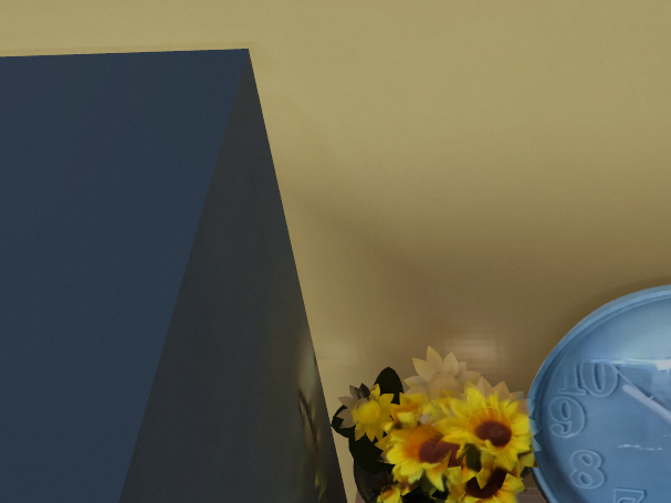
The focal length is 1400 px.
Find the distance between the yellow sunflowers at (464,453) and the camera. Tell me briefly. Close to 103.9cm.
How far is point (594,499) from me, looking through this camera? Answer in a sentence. It's roughly 109.7cm from the lens.
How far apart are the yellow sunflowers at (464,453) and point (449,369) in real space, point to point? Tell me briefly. 6.6cm or so.
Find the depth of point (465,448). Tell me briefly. Approximately 104.0cm.
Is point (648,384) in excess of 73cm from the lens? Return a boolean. True
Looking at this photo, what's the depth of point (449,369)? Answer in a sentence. Point (449,369) sits about 106.7cm away.
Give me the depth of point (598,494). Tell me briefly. Estimated at 109.5cm.
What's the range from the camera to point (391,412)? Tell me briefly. Approximately 105.6cm.
